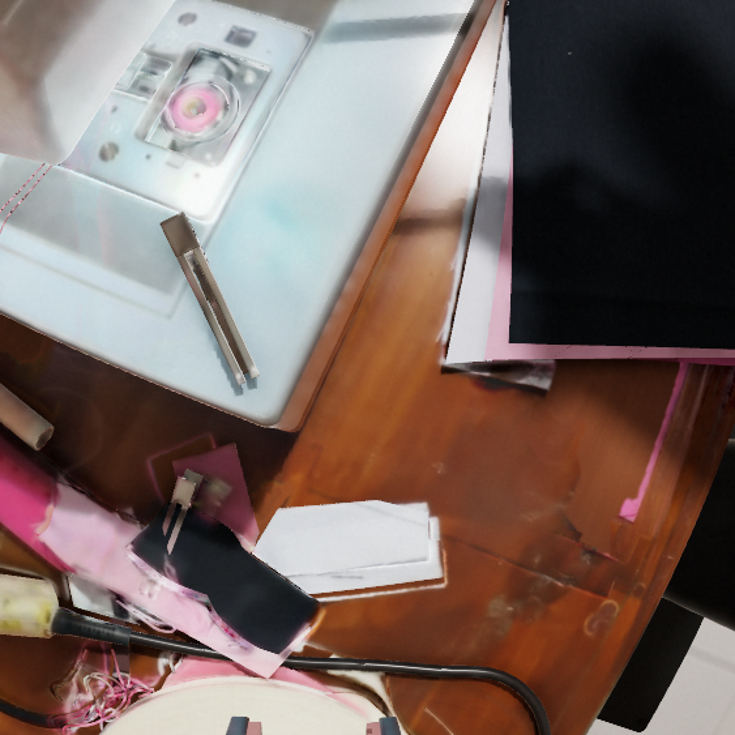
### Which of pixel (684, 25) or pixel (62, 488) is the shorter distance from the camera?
Pixel (62, 488) is closer to the camera.

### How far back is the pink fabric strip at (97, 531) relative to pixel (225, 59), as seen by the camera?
The pink fabric strip at (97, 531) is 5.5 centimetres farther back.

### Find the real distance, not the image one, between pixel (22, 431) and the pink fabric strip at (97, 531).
My estimate is 5.8 centimetres.

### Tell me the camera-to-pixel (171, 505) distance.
Its depth is about 26.7 centimetres.

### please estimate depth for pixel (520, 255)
Estimated at 28.6 centimetres.

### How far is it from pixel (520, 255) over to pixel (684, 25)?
I get 19.1 centimetres.

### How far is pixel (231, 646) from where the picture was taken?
About 26.0 centimetres.

